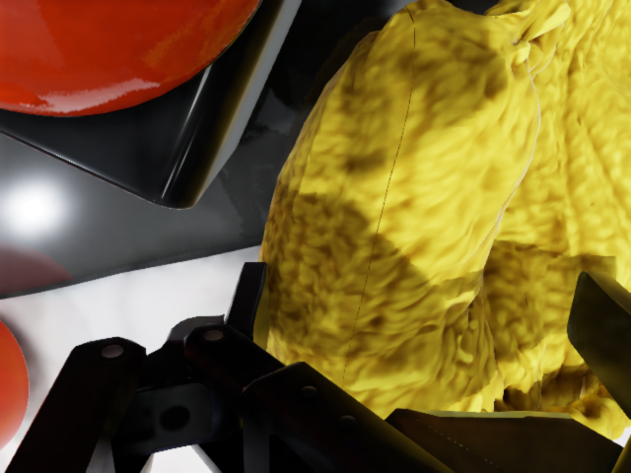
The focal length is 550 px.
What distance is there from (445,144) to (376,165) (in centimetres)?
1.5

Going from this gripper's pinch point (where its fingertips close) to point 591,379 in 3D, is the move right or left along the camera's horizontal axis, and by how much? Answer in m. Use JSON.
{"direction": "right", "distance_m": 0.060}

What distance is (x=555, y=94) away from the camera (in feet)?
0.517

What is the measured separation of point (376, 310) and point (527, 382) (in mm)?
66

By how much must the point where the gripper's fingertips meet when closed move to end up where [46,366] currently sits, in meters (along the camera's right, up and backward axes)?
(-0.135, -0.039, -0.050)

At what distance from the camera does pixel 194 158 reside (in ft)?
0.379

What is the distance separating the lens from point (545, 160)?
0.524 feet

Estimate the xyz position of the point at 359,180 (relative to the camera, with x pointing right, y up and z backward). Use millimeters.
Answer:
(9, 12, -118)

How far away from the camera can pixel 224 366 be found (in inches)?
3.92

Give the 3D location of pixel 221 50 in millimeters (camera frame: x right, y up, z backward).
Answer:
(-17, 34, -100)

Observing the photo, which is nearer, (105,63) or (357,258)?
(105,63)

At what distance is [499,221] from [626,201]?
0.052 meters

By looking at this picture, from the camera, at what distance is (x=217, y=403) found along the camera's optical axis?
0.358 feet

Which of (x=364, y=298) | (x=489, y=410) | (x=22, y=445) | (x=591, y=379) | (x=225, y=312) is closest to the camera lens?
(x=22, y=445)

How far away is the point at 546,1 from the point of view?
0.130 metres

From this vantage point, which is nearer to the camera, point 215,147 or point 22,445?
point 22,445

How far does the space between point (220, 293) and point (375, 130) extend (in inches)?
4.26

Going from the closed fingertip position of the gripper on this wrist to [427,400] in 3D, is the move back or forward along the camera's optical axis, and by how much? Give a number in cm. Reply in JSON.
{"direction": "back", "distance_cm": 2.7}

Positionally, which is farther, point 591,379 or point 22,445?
point 591,379

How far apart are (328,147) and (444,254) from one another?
0.117ft

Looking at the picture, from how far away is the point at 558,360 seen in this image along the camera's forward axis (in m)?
0.175

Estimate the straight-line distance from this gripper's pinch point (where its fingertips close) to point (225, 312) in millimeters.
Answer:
77

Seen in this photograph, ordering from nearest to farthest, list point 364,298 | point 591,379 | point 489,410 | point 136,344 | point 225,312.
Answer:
point 136,344 → point 364,298 → point 489,410 → point 591,379 → point 225,312

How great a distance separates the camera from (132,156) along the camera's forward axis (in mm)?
114

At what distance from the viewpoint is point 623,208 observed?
0.161m

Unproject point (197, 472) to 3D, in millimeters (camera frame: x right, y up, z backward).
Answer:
(-50, -100, -235)
